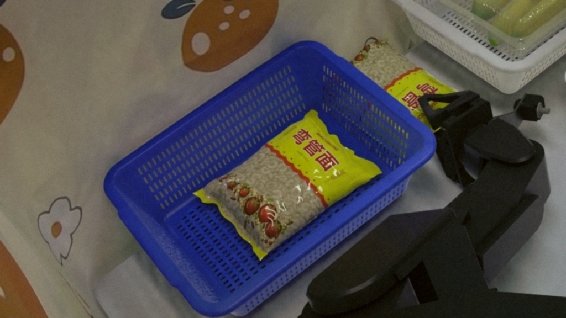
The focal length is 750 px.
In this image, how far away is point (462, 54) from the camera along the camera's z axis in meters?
1.046

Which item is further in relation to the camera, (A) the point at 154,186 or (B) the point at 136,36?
(A) the point at 154,186

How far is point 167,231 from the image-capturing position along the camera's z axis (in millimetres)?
1005

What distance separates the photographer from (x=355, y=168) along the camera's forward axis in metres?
0.982

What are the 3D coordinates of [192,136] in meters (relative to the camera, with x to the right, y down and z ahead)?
(-0.121, -0.030, 1.009)

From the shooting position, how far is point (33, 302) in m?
0.415

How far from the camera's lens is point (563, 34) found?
95.4cm

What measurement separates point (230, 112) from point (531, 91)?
1.363 ft

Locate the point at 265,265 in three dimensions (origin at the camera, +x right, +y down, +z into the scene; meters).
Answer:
(-0.022, 0.135, 0.955)

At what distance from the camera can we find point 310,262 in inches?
36.34

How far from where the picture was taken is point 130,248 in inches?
40.28

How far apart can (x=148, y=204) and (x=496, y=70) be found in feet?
1.615

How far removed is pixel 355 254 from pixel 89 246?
1.348 ft

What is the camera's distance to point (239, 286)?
93.7 cm

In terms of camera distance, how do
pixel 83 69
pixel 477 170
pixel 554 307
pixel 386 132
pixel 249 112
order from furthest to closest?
pixel 249 112, pixel 386 132, pixel 477 170, pixel 83 69, pixel 554 307

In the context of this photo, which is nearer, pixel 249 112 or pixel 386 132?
pixel 386 132

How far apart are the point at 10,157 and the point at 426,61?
61.3cm
